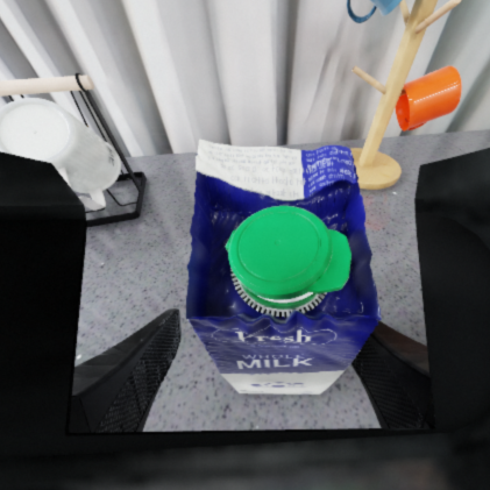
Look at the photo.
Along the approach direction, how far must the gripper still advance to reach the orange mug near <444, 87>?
0.229 m

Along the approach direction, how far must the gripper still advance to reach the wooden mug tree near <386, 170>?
0.303 m

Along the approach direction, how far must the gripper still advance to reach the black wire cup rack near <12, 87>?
0.178 m

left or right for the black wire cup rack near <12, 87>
left

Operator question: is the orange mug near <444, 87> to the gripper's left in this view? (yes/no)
no

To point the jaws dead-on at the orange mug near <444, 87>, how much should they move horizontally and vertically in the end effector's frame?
0.270 m right, 0.208 m up

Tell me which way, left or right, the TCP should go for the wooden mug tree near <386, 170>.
right

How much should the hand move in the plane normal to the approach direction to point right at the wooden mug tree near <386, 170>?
0.249 m right, 0.097 m up

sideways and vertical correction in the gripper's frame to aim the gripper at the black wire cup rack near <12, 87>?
0.277 m left, 0.183 m up

